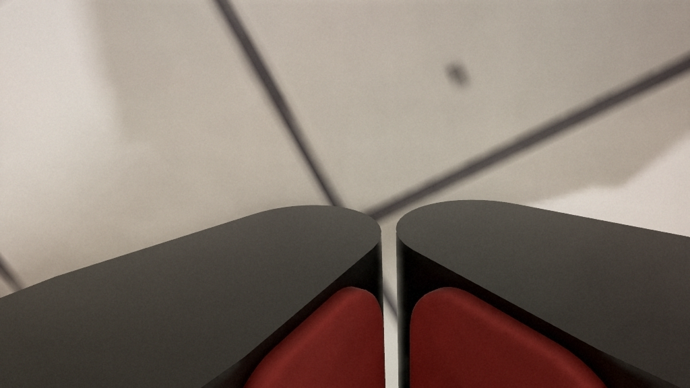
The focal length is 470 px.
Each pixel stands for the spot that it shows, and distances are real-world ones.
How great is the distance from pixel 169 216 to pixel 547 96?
11.2 centimetres

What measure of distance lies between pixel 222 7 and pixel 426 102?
59 mm

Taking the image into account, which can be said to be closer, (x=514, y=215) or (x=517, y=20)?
(x=514, y=215)

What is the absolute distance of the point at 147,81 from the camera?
0.407 ft

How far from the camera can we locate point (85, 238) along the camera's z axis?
0.138 metres

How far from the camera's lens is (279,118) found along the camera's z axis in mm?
128

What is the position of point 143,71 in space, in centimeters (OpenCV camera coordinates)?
(-5.3, -3.3, 12.3)

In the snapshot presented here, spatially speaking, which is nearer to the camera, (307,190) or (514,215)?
(514,215)

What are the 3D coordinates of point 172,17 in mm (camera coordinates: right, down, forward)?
(-44, -45, 119)

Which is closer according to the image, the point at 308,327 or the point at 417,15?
the point at 308,327

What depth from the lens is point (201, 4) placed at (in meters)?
0.118

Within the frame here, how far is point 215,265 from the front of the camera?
6.2 cm

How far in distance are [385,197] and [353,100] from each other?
29mm

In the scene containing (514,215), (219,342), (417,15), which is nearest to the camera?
(219,342)

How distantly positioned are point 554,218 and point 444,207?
1.7 centimetres

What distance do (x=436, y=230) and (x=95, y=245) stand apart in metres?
0.113

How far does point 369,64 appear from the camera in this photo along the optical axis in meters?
0.124

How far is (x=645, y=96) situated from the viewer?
5.03 inches

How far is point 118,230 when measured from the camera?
138 mm

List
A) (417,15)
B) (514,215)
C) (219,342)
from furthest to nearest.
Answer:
(417,15) → (514,215) → (219,342)

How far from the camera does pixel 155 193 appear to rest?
0.134 m

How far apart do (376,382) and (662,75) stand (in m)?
0.117

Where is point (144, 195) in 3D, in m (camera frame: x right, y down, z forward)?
(-0.058, 0.000, 0.134)
